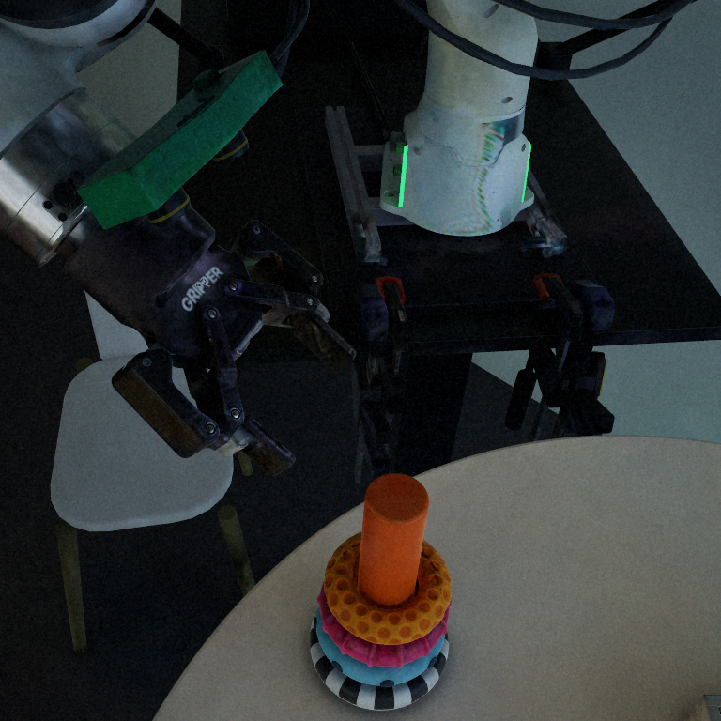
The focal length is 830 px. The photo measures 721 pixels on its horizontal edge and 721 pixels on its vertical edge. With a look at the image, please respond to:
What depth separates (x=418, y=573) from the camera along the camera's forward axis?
23.15 inches

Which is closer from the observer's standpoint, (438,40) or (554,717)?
(554,717)

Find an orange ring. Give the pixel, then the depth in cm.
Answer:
(434, 599), 56.5 cm

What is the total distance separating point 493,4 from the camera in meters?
0.816

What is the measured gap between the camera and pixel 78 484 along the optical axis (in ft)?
4.911

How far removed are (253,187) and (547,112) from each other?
1.624ft

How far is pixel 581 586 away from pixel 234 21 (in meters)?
1.105

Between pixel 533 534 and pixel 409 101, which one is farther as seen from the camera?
pixel 409 101

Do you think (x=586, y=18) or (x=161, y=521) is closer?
(x=586, y=18)

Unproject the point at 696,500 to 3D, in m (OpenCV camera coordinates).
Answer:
(0.308, 0.129, 0.765)

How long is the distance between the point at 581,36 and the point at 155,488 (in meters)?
1.046

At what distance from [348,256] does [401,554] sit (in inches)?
19.54

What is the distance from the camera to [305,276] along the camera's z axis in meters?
0.520

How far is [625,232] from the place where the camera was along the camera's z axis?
3.431 ft

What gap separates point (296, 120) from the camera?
120.5cm

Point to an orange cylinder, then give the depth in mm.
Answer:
[395, 573], 536 mm

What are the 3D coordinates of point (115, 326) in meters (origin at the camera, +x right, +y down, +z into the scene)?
(-0.497, -0.069, 1.686)

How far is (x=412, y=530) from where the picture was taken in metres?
0.508

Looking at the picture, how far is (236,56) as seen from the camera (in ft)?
4.448
